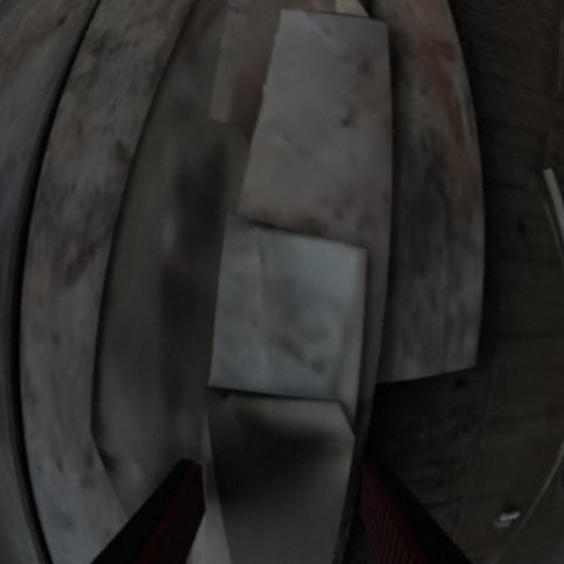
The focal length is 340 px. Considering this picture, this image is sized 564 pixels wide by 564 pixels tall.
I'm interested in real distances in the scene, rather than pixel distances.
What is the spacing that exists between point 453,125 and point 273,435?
13.8 centimetres

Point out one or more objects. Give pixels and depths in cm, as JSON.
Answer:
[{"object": "small flat scrap", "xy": [275, 515], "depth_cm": 10.4}, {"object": "white wood strip", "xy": [301, 346], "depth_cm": 10.8}]

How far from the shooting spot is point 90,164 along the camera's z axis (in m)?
0.13

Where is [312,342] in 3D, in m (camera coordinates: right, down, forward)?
(0.010, 0.020, 0.108)

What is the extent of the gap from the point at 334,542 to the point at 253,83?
0.608 feet

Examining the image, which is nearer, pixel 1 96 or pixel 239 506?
pixel 239 506

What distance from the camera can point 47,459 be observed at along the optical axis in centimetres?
11.9

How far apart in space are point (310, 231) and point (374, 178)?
0.03 meters

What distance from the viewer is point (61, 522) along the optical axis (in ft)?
0.38

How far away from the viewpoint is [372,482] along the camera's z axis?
0.09m

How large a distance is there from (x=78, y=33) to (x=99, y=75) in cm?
4.5

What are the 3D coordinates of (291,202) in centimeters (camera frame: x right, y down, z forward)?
(0.3, -2.7, 11.3)

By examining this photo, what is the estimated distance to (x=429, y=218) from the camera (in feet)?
0.38

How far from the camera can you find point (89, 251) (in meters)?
0.12

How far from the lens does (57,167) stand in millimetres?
126

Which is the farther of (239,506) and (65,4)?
(65,4)

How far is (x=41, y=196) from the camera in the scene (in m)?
0.13
